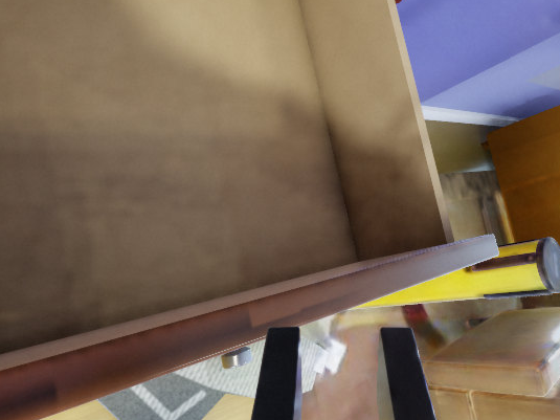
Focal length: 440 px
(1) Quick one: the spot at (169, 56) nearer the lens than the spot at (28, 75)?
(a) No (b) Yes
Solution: (a) No
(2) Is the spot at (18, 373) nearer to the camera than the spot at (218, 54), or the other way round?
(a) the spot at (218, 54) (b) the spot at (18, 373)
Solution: (b) the spot at (18, 373)
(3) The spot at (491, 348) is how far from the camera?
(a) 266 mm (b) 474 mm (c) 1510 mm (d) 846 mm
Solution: (c) 1510 mm
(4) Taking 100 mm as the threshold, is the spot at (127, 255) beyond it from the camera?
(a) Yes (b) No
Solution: (a) Yes
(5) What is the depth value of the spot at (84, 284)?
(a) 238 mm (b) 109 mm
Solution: (a) 238 mm
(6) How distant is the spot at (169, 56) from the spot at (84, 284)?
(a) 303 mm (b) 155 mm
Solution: (b) 155 mm
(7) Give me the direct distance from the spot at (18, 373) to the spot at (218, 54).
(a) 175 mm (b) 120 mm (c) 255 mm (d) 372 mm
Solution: (c) 255 mm
